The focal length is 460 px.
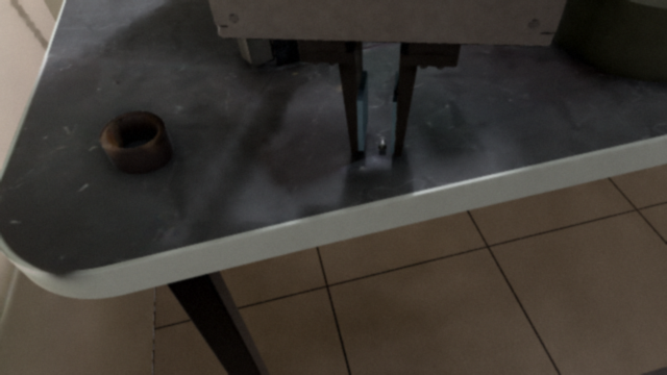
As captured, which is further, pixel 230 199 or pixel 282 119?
pixel 282 119

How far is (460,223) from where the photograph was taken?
1.144 m

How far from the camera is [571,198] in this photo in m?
1.172

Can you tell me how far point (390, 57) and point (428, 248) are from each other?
0.815 meters

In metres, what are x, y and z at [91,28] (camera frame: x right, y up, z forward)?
(-0.217, 0.142, 0.409)

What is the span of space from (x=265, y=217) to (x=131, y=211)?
0.258ft

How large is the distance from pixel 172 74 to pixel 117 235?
0.152 metres

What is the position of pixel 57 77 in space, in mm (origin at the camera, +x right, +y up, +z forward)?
(-217, 87, 360)

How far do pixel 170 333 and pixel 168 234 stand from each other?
851 mm

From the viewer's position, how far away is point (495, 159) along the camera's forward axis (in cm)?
27.0

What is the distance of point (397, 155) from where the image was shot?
0.271 metres

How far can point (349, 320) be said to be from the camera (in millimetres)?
994

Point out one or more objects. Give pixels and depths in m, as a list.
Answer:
- small brown tape roll (147,121): 0.292 m

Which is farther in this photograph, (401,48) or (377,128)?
(377,128)

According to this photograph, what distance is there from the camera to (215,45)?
376mm

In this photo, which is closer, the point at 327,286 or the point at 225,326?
the point at 225,326

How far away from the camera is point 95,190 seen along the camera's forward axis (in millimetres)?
276

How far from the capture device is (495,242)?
1.100 meters
